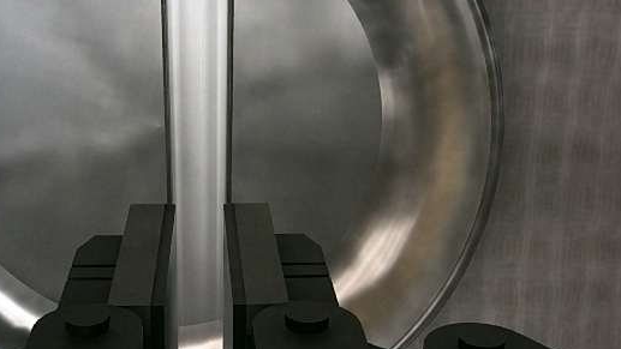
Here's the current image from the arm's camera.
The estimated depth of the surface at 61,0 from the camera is 215 millimetres.
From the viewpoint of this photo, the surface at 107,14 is 217 millimetres away.
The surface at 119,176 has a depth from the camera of 229 millimetres.
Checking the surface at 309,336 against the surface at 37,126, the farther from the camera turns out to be the surface at 37,126.
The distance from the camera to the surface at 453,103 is 226 millimetres.
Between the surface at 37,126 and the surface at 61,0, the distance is 28 millimetres.
